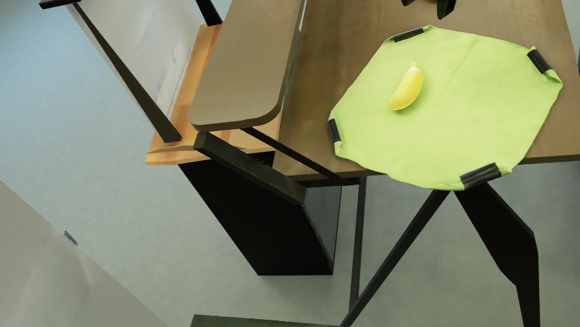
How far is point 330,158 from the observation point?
79.9 centimetres

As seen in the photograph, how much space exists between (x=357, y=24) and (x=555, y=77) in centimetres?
36.2

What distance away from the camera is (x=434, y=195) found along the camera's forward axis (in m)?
0.84

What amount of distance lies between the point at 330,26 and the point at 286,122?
0.24m

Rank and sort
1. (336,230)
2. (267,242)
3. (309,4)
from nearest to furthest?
(309,4) < (267,242) < (336,230)

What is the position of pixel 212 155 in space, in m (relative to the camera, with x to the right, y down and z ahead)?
(-0.107, -0.010, 0.739)

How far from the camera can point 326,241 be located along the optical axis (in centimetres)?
140.9

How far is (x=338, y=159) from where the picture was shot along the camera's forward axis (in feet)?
2.60

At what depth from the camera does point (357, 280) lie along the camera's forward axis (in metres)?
1.33

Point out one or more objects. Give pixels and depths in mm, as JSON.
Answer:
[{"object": "green cloth", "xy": [500, 109], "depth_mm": 760}, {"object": "yellow banana", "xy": [413, 82], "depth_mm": 806}]

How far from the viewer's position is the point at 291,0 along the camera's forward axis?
0.86 metres

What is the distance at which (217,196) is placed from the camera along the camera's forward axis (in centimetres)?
126.0

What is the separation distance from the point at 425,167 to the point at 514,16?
32.8 centimetres

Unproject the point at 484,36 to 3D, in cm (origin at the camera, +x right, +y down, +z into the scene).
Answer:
(30.9, -20.2, 86.0)

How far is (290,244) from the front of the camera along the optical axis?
1391 mm

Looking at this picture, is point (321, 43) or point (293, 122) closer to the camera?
point (293, 122)

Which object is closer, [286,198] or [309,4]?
[286,198]

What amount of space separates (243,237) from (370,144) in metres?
0.69
